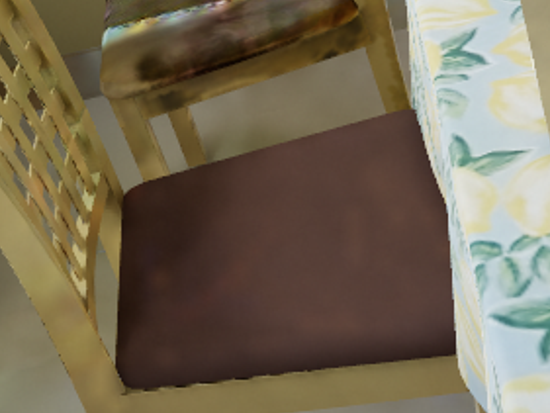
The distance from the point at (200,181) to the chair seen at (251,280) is 8.2 inches.
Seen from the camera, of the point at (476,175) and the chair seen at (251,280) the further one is the chair seen at (251,280).
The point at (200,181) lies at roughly 52.7 inches from the camera.
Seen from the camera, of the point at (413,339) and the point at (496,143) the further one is the point at (413,339).
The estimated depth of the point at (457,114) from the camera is 33.5 inches.
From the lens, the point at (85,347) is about 43.6 inches away.
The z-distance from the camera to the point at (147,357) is 44.6 inches.
